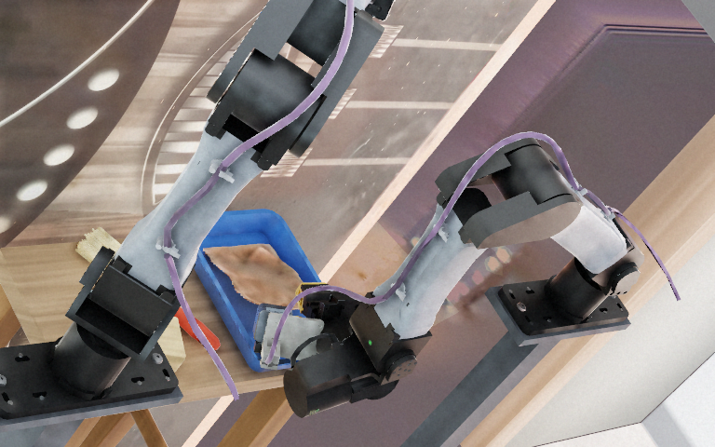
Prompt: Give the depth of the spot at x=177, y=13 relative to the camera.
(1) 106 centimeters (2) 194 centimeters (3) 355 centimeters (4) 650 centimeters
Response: 2

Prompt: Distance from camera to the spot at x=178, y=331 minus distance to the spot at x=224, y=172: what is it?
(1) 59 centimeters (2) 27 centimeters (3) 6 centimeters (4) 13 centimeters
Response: 1

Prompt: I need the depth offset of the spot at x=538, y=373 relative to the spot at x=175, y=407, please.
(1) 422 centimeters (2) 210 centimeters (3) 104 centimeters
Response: 3

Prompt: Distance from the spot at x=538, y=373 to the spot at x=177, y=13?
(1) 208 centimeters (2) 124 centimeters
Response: 1

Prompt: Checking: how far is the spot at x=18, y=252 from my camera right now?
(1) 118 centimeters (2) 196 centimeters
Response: 2

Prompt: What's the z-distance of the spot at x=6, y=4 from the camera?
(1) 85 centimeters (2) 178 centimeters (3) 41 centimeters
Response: 2

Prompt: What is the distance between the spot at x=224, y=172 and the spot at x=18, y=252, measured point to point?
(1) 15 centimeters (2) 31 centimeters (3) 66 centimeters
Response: 3

